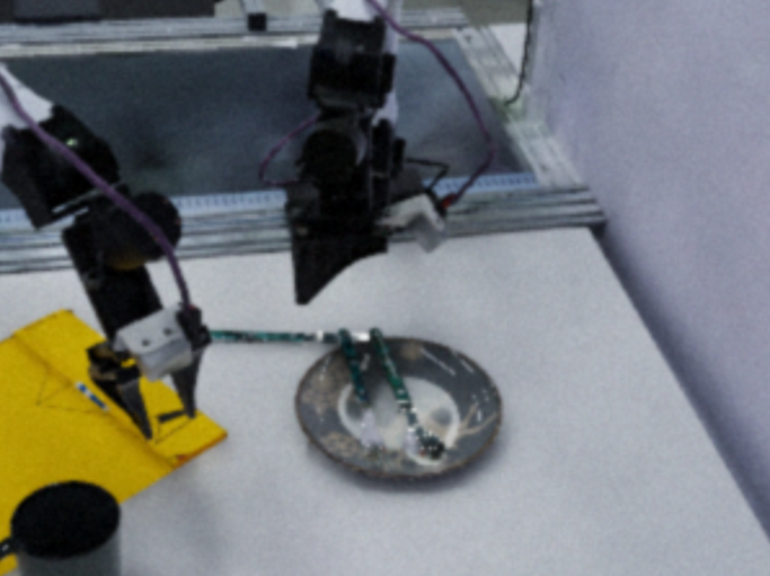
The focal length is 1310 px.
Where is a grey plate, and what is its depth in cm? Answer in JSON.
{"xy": [453, 404], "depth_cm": 140.3}
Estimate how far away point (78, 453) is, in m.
1.301
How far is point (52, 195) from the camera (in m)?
1.120
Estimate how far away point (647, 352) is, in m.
1.514
